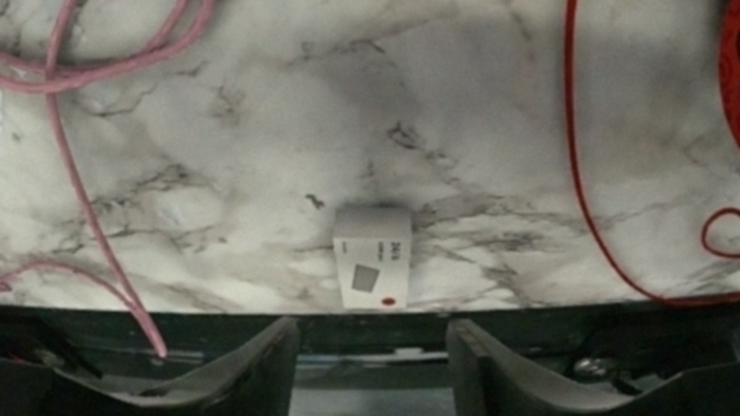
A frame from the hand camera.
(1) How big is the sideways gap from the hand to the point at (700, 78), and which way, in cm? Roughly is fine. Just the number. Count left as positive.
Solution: -12
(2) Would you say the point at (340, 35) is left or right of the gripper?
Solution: left
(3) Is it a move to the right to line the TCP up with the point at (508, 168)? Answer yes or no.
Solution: Yes.
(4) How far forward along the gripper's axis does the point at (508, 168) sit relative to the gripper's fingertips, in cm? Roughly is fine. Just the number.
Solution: 5
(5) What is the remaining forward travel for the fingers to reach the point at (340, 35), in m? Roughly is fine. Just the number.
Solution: 0.04
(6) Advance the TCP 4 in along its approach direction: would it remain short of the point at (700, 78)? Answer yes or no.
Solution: No.
